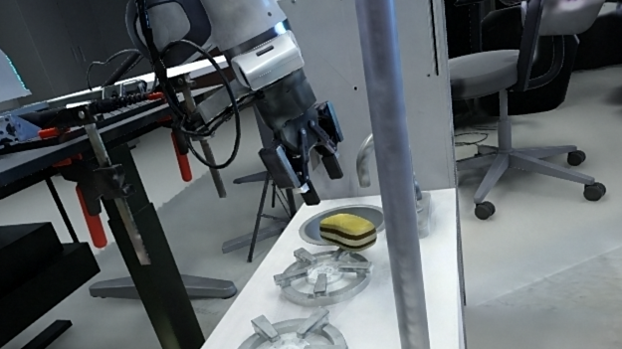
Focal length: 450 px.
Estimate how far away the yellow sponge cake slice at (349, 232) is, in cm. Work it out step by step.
Actual span ≈ 8.7 cm
Edges: (320, 222), (376, 241)
Span in pixels = √((376 - 320)² + (241 - 222)²) = 59 px
Distance = focal length × actual span / span in pixels = 450 × 8.7 / 59 = 66.4 cm
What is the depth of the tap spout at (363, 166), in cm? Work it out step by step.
Actual span ≈ 7.5 cm
Edges: (362, 187), (366, 138)
Span in pixels = √((366 - 362)² + (187 - 138)²) = 49 px
Distance = focal length × actual span / span in pixels = 450 × 7.5 / 49 = 68.9 cm
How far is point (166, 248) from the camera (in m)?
0.90
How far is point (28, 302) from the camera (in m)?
1.11
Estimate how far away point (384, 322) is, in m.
0.52
